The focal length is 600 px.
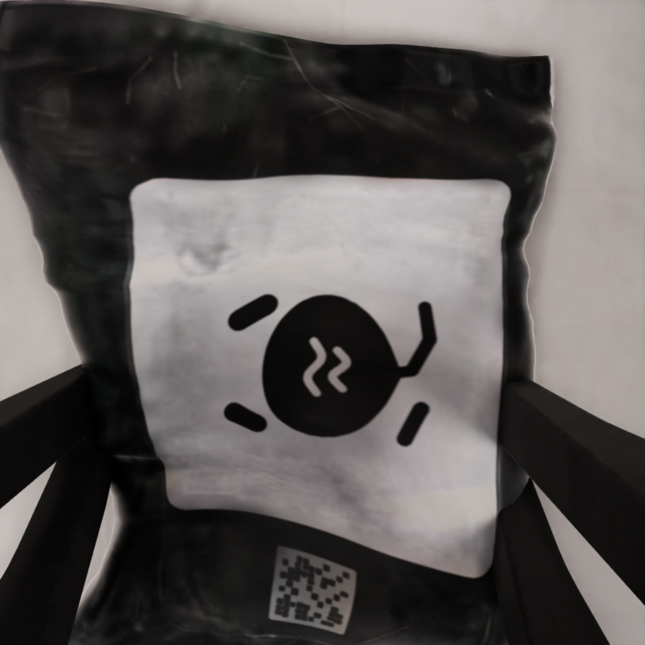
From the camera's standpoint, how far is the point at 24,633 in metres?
0.082

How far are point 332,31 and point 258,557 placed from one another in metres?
0.093

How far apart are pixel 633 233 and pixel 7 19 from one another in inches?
4.33

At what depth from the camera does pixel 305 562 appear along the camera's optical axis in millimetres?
100

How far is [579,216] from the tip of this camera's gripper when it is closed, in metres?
0.062

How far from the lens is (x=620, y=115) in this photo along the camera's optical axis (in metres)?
0.109

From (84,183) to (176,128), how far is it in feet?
0.051

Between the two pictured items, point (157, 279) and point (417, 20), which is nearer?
point (157, 279)

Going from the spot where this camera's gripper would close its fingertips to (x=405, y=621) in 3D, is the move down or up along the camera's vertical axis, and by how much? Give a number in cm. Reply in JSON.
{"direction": "down", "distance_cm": 3.8}

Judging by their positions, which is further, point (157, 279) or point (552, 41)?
point (552, 41)

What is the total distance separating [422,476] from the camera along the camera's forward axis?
0.298 feet

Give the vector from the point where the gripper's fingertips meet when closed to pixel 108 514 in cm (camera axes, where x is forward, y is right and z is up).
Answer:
(1.7, -3.9, -2.8)

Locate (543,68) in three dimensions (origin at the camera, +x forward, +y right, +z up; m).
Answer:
(0.103, 0.038, 0.044)

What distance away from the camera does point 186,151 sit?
87 millimetres

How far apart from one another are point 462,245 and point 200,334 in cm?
4.0

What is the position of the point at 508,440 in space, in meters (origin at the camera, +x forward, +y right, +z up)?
(0.087, 0.027, -0.017)

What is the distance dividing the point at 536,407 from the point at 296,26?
0.254 ft

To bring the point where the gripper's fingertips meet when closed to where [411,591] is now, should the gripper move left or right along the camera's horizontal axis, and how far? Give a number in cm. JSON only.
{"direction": "right", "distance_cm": 2.0}

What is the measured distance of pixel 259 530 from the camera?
100 mm

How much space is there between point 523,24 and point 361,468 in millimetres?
82

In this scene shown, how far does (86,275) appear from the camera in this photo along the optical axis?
0.085 metres

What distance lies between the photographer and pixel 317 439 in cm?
9.2

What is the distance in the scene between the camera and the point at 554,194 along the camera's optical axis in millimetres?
112

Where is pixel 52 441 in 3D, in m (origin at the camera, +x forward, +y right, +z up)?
(0.083, -0.037, -0.016)
